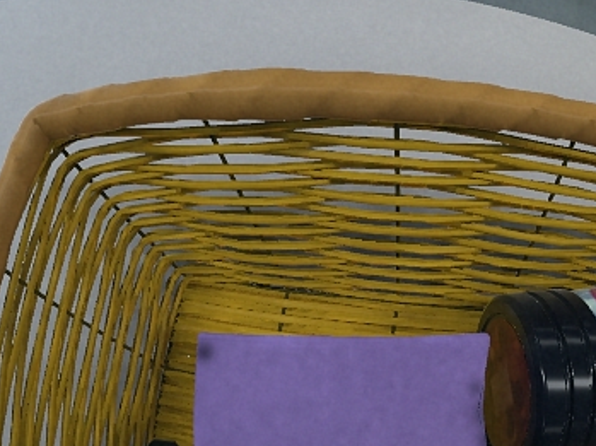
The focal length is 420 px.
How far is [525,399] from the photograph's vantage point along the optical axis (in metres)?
0.08

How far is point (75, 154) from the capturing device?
105 millimetres

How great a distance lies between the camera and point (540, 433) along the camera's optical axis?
72 millimetres

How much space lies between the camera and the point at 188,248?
0.431 feet

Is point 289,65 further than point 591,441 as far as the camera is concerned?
Yes

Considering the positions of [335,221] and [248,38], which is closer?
[335,221]

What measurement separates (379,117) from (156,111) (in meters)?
0.05

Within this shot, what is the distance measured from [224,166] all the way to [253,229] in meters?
0.02

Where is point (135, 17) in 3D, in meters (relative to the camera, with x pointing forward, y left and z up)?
(0.201, 0.091, 0.111)

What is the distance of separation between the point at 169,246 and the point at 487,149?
0.10 metres

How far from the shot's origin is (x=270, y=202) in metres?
0.11

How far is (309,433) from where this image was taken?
72 millimetres

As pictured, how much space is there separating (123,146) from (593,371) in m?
0.13

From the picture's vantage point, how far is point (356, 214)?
0.11 m

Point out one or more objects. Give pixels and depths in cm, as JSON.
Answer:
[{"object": "yellow basket", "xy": [82, 110], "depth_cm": 9.3}, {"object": "purple block", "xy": [294, 433], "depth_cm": 7.2}]

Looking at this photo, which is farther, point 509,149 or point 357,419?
point 509,149

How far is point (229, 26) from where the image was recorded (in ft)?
0.62

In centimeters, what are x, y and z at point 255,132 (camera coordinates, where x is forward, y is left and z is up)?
(9.9, 1.0, 2.2)
